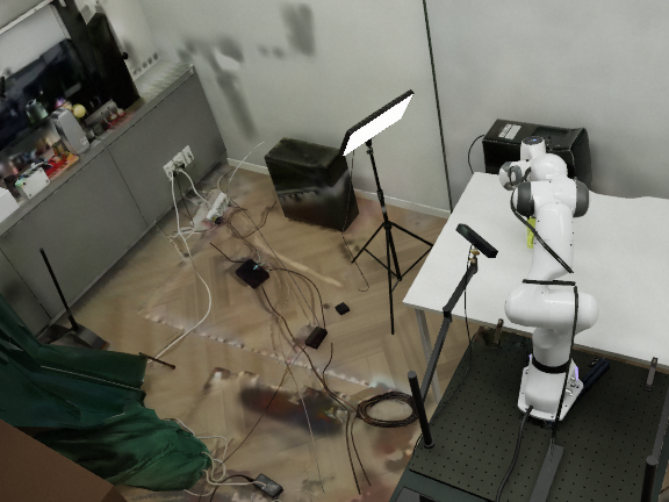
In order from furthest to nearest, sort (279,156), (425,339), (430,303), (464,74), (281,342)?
1. (279,156)
2. (281,342)
3. (464,74)
4. (425,339)
5. (430,303)

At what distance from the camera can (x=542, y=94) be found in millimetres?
3217

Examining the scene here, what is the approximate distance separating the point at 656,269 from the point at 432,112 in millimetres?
1444

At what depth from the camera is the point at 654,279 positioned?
2604 millimetres

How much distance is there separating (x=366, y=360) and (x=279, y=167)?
122.8cm

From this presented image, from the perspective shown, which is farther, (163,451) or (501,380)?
(163,451)

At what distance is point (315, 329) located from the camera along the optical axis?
12.162 ft

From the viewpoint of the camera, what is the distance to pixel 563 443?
85.10 inches

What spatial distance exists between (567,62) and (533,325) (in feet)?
4.803

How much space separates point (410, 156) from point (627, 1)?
147.1 cm

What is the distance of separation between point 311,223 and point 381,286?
0.714 m

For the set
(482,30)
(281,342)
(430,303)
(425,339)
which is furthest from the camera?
(281,342)

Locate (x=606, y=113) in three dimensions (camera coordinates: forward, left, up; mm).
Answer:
(3106, -1163, 588)

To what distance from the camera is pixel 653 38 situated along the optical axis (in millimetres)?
2777

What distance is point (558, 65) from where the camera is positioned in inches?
121.18

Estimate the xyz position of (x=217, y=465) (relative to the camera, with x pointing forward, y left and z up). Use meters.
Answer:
(3.290, 0.525, -0.965)

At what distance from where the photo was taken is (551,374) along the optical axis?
7.122 ft

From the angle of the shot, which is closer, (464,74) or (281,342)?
(464,74)

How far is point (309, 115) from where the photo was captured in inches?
164.88

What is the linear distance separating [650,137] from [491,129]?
2.189 feet

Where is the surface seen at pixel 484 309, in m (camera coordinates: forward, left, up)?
(2.675, -0.552, -0.215)

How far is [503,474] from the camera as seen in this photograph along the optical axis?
2.132 meters

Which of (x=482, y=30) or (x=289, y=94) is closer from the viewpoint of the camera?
(x=482, y=30)
